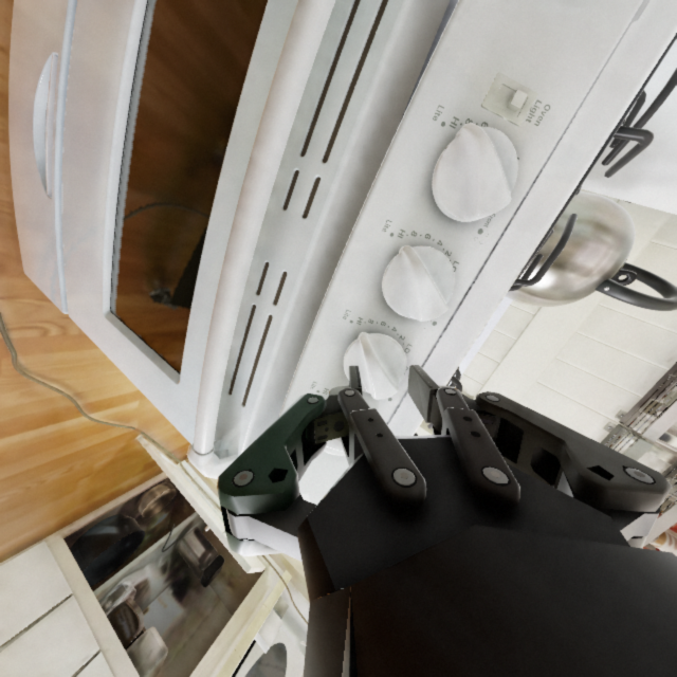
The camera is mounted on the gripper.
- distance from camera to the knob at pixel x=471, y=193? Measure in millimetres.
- 143 millimetres
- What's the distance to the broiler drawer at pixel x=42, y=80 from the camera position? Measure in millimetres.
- 361 millimetres
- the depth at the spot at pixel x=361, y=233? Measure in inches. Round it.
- 7 inches
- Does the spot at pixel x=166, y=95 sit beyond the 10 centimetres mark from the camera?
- Yes
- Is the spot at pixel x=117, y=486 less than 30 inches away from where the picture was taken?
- No
